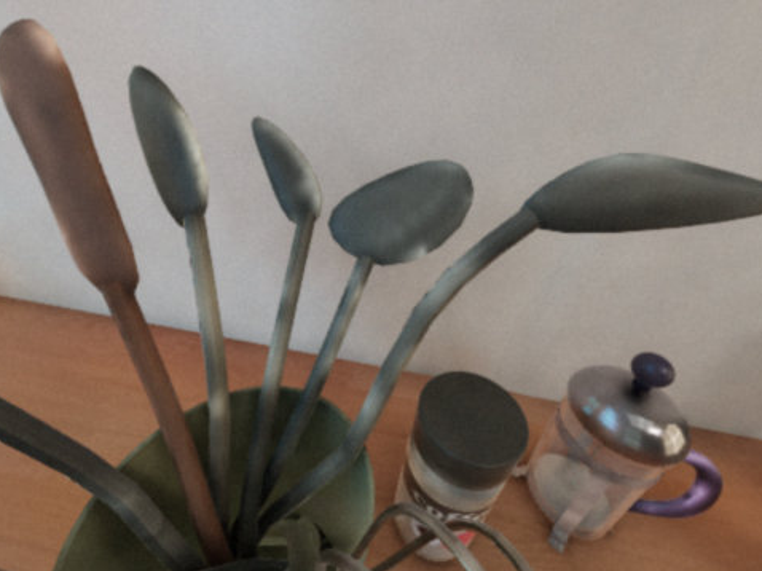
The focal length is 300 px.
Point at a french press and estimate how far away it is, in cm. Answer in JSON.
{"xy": [608, 399], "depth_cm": 20.0}
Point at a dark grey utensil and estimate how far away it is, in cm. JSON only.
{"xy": [601, 192], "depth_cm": 11.8}
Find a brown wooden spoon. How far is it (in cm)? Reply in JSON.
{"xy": [75, 195], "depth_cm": 13.2}
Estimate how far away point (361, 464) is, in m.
0.165
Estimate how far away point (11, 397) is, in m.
0.316
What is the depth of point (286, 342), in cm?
18.1
